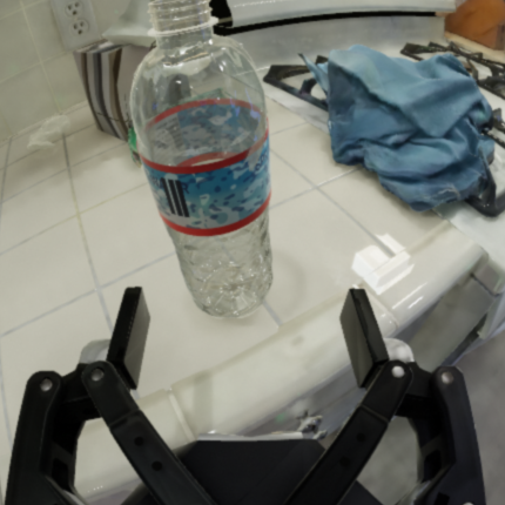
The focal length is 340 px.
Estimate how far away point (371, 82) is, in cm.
31.9
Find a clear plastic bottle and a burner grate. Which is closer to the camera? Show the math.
Clear plastic bottle: at (216, 118), depth: about 11.7 cm
Burner grate: at (487, 83), depth: about 49.1 cm
Depths: 11.7 < 49.1
Closer to the camera: clear plastic bottle
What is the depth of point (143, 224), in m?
0.309
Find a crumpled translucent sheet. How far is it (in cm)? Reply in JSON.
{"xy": [45, 135], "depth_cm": 45.2}
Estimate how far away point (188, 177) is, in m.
0.133
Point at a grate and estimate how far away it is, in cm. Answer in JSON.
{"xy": [281, 71], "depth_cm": 53.6}
